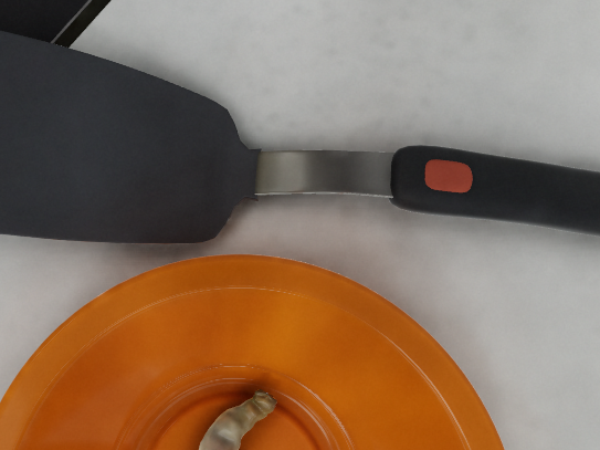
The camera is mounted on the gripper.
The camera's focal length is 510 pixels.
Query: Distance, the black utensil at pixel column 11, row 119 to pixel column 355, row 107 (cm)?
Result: 14.0 cm
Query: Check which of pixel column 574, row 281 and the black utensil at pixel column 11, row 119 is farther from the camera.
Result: pixel column 574, row 281
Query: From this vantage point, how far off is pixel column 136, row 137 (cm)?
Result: 19.3 cm
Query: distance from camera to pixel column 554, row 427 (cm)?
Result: 22.2 cm
